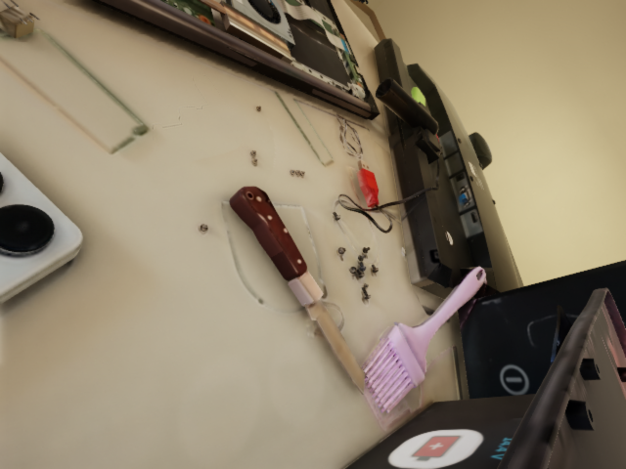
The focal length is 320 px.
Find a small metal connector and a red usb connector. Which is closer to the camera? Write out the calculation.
Small metal connector: at (10, 22), depth ≈ 15.4 cm
Red usb connector: at (366, 186), depth ≈ 31.4 cm
Comparison: 15.4 < 31.4
Closer to the camera: small metal connector
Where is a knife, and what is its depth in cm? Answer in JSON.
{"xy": [293, 266], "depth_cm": 20.5}
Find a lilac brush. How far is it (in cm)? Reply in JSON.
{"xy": [394, 355], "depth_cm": 24.6}
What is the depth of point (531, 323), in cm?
28.0
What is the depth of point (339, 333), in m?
0.22
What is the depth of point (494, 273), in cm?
37.5
